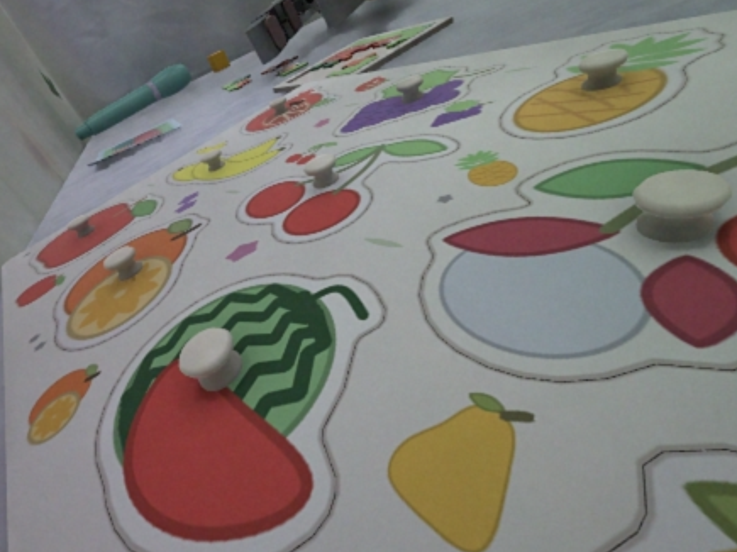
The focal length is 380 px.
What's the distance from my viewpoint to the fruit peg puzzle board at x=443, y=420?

0.054 metres

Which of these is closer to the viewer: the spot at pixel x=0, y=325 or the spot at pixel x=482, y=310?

the spot at pixel x=482, y=310

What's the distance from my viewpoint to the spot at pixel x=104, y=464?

0.061 metres

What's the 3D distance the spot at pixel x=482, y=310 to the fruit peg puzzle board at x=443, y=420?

0.021 metres

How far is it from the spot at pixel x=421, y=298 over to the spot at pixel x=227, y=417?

0.040 metres

